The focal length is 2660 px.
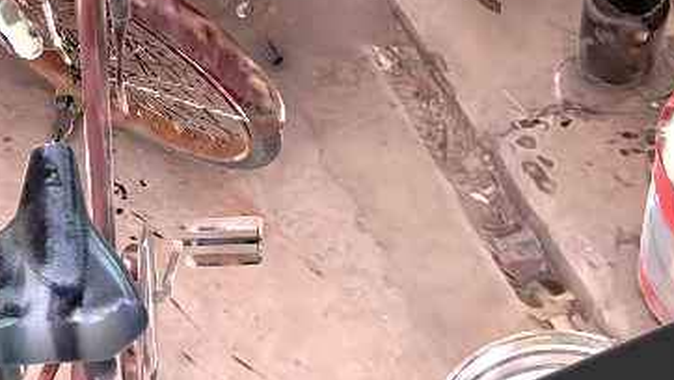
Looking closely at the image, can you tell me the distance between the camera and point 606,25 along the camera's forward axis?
12.933 ft

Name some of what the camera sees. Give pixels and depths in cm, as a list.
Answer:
- black jar [604,54]: 398.7 cm

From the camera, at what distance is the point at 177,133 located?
393.6 centimetres

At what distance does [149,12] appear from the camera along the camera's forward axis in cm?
344.3

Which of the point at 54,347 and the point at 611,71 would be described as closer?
the point at 54,347

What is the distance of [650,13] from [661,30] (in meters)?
0.062

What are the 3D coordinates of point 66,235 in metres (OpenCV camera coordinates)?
(-0.296, 0.050, 2.904)

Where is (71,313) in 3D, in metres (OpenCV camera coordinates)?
(-0.283, 0.132, 2.832)

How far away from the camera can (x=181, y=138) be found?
12.891ft

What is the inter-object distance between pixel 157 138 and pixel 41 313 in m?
1.143

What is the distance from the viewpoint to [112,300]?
2.844 metres

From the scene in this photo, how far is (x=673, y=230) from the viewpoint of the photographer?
11.760 feet

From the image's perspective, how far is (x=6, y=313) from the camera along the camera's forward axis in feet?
9.315

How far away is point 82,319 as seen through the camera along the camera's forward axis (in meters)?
2.827

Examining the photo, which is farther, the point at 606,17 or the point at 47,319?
the point at 606,17

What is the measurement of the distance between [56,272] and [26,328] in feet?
0.260

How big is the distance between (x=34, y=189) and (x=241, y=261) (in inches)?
25.09
